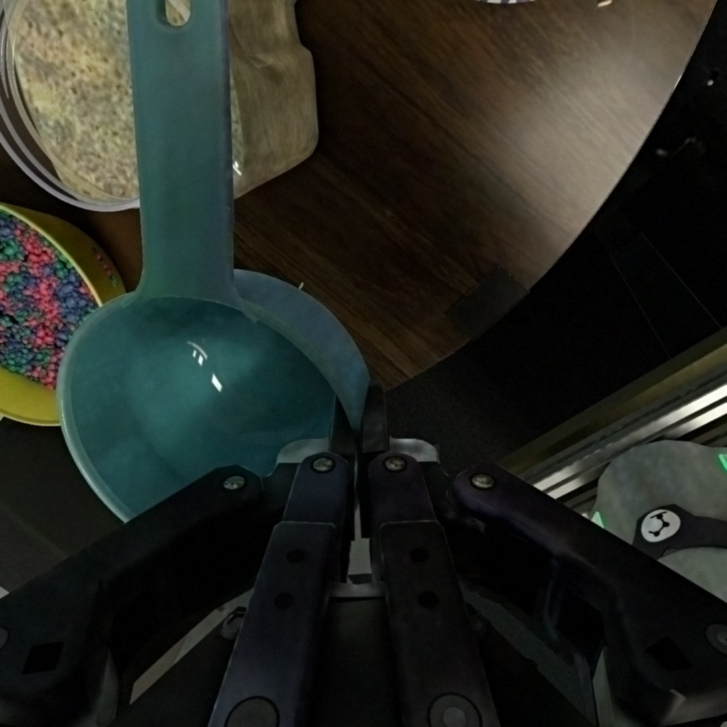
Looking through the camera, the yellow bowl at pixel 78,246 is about 37 cm away.
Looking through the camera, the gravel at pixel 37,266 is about 39 cm away.
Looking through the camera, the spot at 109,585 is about 9 cm away.
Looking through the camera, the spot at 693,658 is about 8 cm away.
